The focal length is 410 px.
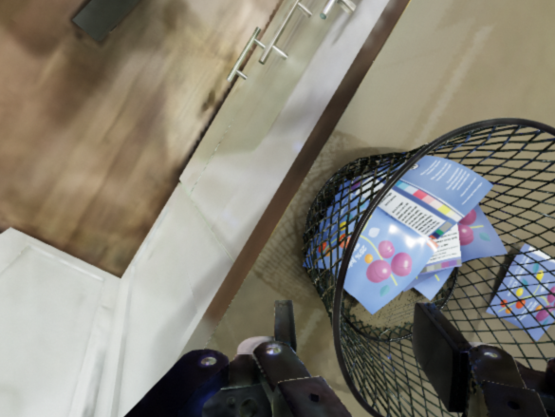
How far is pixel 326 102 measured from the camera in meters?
0.347

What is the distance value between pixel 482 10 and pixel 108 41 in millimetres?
982

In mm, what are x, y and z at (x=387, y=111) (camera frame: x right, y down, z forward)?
(79, -69, 296)

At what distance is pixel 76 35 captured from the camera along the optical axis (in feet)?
3.336

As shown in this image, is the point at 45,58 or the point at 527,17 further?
the point at 45,58

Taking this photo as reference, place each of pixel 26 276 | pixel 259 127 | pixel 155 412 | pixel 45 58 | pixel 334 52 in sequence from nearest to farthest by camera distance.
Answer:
pixel 155 412 < pixel 334 52 < pixel 259 127 < pixel 26 276 < pixel 45 58

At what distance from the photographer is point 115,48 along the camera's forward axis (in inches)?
41.28

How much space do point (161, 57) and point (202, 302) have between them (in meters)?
0.894

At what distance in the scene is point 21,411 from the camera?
458 mm

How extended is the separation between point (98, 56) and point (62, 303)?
2.105 ft

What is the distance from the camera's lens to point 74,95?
103.6 cm

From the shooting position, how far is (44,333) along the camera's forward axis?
625 millimetres

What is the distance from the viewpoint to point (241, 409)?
116 millimetres

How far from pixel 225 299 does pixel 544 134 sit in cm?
29.0

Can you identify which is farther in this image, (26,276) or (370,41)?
(26,276)

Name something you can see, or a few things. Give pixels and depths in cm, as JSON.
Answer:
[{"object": "packet", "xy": [453, 256], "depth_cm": 29.1}, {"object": "waste basket", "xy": [338, 340], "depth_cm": 18.4}]

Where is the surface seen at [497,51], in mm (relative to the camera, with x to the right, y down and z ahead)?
(166, -119, 316)

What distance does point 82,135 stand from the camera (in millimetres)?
1056
